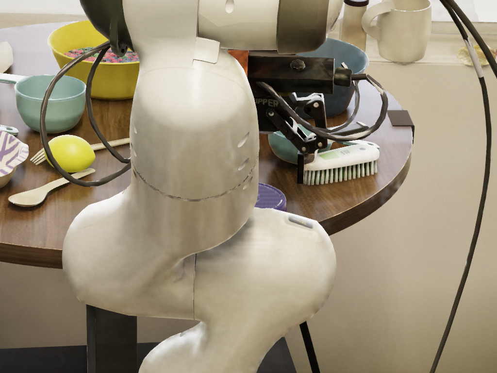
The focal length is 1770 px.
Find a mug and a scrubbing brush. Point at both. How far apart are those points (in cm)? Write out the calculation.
Mug: pixel (412, 19), depth ≈ 301.5 cm
Scrubbing brush: pixel (323, 162), depth ≈ 213.7 cm
Gap across the image ≈ 31.8 cm
Depth gap = 301.5 - 213.7 = 87.8 cm
Straight-line distance = √(gap across the image² + depth gap²) = √(31.8² + 87.8²) = 93.4 cm
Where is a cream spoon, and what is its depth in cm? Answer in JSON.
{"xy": [19, 199], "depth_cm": 207.1}
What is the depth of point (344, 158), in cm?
215.1
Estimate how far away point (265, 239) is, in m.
1.62
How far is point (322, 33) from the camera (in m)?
1.42
